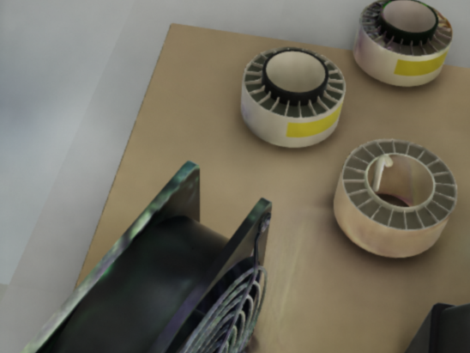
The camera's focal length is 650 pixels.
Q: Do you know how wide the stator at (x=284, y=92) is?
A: 6 centimetres
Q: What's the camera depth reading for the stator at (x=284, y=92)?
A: 40 centimetres
